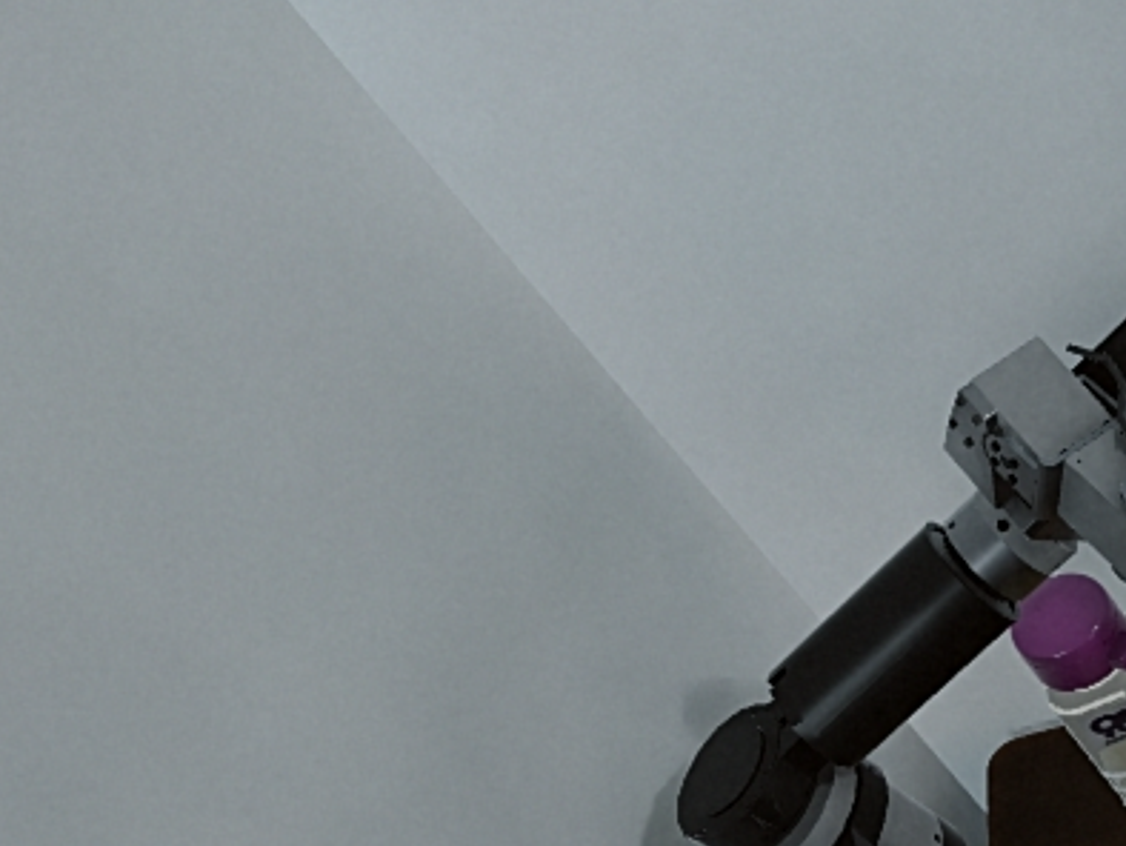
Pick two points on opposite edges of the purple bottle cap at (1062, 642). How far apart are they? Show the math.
Physical size ≈ 4.7 cm
Edge pixels: (1029, 667), (1117, 604)
Apparent size = √((1117 − 1029)² + (667 − 604)²) = 108 px
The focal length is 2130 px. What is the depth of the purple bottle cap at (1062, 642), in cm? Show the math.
Depth = focal length × physical size ÷ apparent size = 2130 × 4.7 ÷ 108 = 92.7 cm
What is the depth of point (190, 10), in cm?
80.3
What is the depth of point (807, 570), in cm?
111.5
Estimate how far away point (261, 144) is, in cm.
81.9
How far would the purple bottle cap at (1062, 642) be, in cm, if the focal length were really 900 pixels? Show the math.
Depth = focal length × physical size ÷ apparent size = 900 × 4.7 ÷ 108 = 39.2 cm
